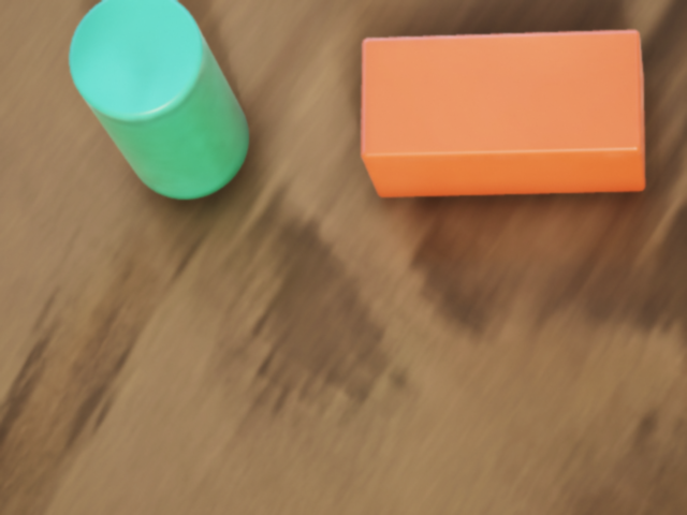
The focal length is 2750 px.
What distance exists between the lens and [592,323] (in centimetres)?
60.9

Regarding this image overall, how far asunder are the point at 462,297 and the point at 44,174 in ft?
0.33

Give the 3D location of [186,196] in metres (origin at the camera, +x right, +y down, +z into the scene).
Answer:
(-0.036, -0.014, 0.626)

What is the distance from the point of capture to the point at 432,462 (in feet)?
1.99

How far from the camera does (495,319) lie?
2.009 ft

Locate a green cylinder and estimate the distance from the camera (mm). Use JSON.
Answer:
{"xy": [143, 98], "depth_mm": 570}

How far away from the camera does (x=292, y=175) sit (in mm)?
627

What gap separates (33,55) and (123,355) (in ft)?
0.25

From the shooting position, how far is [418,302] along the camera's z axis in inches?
24.24

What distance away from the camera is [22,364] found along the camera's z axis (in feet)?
2.05

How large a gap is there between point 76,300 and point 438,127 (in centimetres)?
9.6

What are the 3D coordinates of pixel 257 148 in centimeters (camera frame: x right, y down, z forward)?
(-2.0, -2.5, 63.0)

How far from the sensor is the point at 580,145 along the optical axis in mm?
587

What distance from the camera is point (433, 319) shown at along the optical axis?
614mm
